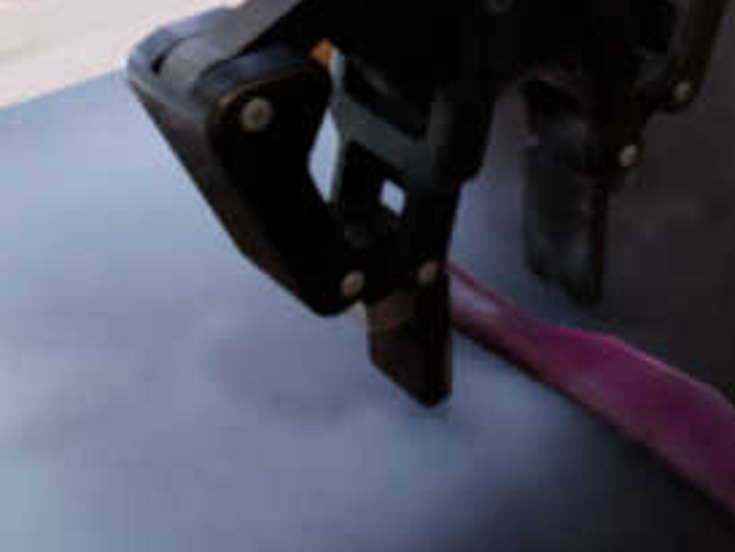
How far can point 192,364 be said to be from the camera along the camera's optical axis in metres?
0.319

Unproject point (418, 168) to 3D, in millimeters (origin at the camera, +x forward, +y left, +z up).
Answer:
(237, -9, 20)

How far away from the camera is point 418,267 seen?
24.8 cm

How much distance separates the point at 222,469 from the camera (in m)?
0.285

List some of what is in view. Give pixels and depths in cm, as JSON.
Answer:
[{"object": "purple plastic knife", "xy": [593, 378], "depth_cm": 28.0}]

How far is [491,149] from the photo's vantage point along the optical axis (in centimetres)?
38.0

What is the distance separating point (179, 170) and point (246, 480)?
0.491ft

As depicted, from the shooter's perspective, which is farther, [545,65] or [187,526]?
[187,526]

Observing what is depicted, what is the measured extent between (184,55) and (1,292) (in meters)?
0.176

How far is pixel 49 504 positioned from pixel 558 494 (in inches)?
4.32

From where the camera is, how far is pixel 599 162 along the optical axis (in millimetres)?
274

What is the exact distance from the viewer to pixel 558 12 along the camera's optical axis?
9.49 inches

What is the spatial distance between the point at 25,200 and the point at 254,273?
98 millimetres

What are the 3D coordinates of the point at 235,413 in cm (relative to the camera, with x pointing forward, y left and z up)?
(30.0, 3.0, -3.1)

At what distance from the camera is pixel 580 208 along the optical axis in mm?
286

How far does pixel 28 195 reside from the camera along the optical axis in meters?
0.410
